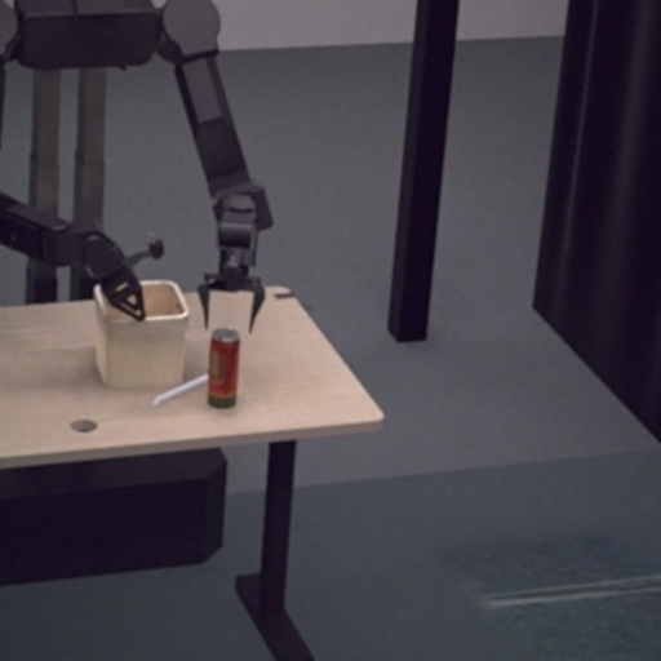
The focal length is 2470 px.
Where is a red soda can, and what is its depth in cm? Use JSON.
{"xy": [226, 338], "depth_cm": 447.5}
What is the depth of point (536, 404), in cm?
603.0
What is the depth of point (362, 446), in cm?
577.1
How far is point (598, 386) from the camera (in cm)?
614.5
